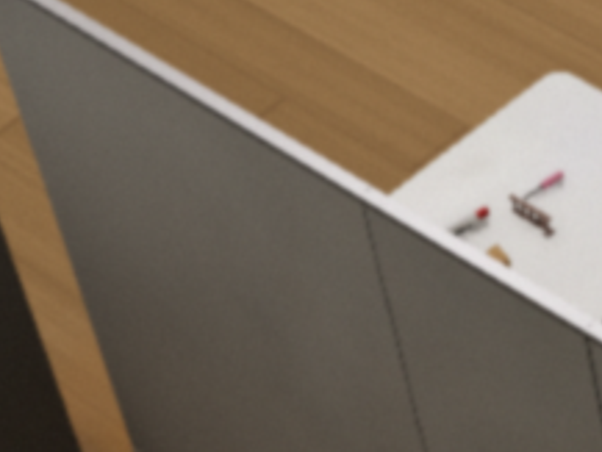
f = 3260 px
Along the viewing direction, how far away is pixel (253, 295)? I need it in meters. Return JSON.
Answer: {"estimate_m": 4.61}
Along the viewing direction, how far away is pixel (359, 314)? I need it in meters. Return JSON.
Answer: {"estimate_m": 4.37}
Along the viewing direction, how far away is pixel (209, 142)? I need it in meters. Return JSON.
Answer: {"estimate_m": 4.41}
Along the viewing direction, how far away is pixel (284, 239)? I need it in meters. Return JSON.
Answer: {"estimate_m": 4.41}
